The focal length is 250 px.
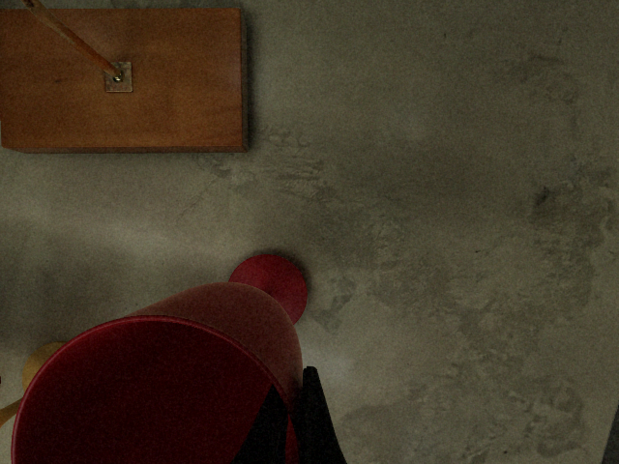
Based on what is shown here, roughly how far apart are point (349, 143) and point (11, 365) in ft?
1.300

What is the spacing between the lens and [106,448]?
0.095 m

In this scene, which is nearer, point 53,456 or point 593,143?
point 53,456

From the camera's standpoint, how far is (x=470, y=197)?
0.805 ft

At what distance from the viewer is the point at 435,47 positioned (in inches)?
9.55

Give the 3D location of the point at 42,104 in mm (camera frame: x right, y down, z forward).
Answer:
(-233, -111, 221)

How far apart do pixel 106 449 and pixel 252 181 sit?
19.9 centimetres

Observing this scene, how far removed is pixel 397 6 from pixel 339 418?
40.3cm

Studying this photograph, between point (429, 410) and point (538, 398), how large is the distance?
10.8 centimetres

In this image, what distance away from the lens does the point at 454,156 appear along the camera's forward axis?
0.245 metres

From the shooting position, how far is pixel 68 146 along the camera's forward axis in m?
0.222

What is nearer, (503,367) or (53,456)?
(53,456)

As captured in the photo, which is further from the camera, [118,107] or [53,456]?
[118,107]

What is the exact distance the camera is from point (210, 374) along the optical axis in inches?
5.84

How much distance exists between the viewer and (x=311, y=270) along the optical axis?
246 mm

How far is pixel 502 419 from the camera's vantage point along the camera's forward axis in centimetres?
25.0

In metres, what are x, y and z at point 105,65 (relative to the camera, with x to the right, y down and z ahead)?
(-0.162, -0.133, 0.201)
